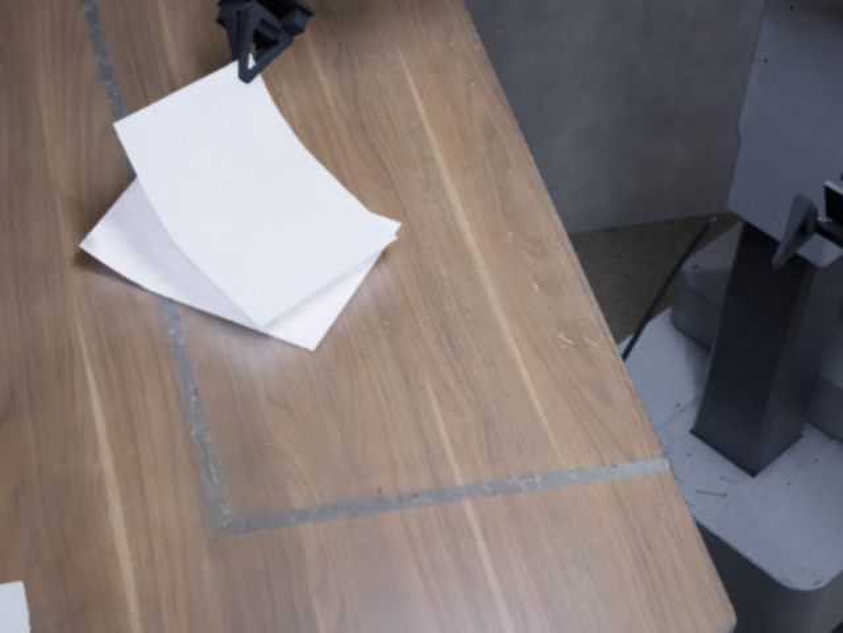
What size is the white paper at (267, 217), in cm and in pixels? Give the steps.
Real size ≈ 26.9 cm
Endpoints: (166, 96), (324, 285)
Size in pixels = √((324 − 166)² + (285 − 96)²) = 246 px
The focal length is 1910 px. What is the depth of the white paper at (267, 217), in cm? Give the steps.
Depth = focal length × real size ÷ size in pixels = 1910 × 26.9 ÷ 246 = 208.9 cm
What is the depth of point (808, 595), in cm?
265.1
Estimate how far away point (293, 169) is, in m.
2.156
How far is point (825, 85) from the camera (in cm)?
229.8
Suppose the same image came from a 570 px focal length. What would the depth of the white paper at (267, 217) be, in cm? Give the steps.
Depth = focal length × real size ÷ size in pixels = 570 × 26.9 ÷ 246 = 62.3 cm
